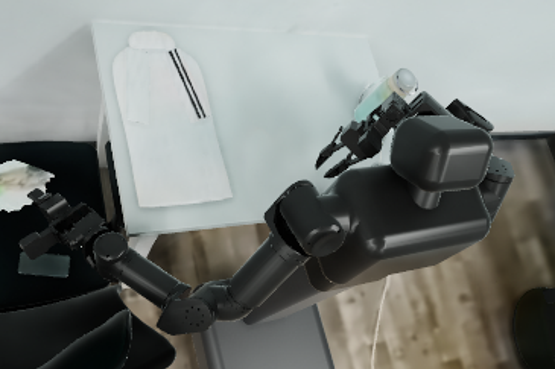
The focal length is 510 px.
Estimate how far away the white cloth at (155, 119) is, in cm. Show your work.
Actual size: about 24.1 cm
Edge pixels: (124, 126), (210, 109)
Apparent size = sqrt((210 - 124)^2 + (126 - 109)^2) = 88 px
Depth = focal length * actual size / apparent size = 510 * 24.1 / 88 = 139.7 cm
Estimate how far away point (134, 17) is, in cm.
141.9
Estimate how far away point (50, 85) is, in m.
1.624
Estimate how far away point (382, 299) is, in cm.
233.5
